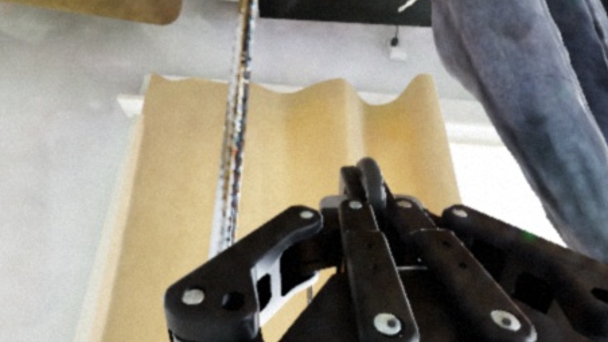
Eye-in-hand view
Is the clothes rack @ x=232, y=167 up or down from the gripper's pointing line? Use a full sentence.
To aim directly at the clothes rack @ x=232, y=167, the end effector must shift, in its own frame, down.
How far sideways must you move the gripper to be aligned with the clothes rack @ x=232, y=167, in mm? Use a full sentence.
Laterally, the clothes rack @ x=232, y=167 lies away from the gripper tips by 90 millimeters to the left.
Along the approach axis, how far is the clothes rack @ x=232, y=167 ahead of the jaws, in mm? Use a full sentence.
To be level with the clothes rack @ x=232, y=167, the gripper must still advance 164 millimeters.
